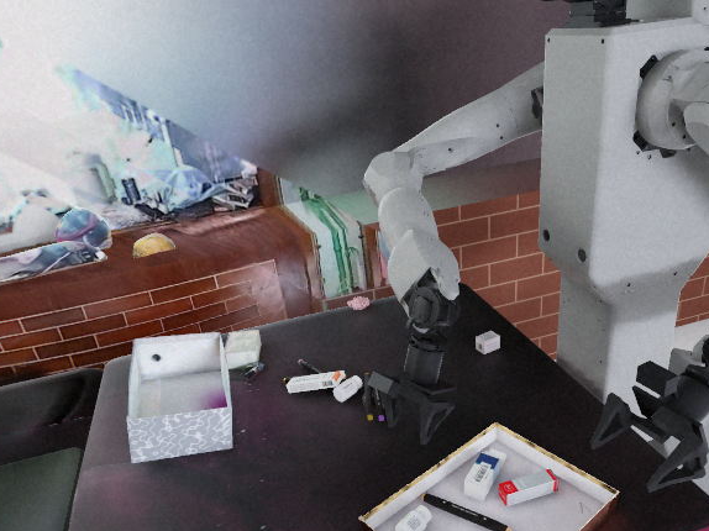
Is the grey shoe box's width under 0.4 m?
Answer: Yep.
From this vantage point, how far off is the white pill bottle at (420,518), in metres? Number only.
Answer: 0.89
